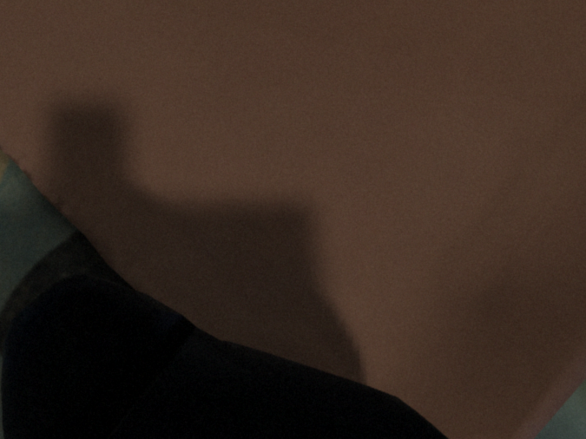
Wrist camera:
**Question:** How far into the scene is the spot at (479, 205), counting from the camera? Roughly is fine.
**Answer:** 26 centimetres.

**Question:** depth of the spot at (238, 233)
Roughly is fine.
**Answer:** 25 centimetres.

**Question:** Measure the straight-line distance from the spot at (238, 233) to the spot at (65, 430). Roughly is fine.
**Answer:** 14 centimetres.

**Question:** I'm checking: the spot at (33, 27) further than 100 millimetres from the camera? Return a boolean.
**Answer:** True

